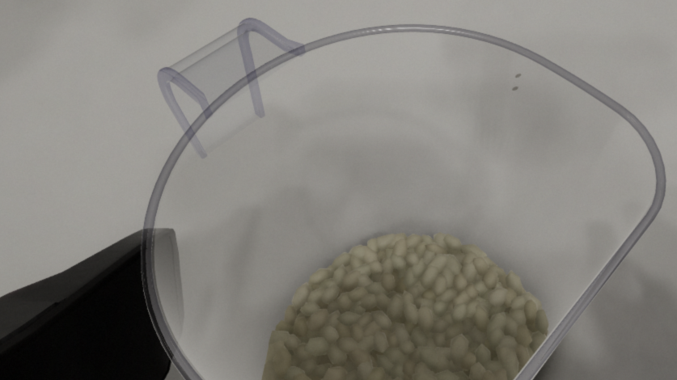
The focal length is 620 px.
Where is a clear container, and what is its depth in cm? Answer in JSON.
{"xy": [417, 162], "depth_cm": 13.4}
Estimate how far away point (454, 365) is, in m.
0.131
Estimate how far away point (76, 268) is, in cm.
9.5
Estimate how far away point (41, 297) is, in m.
0.085
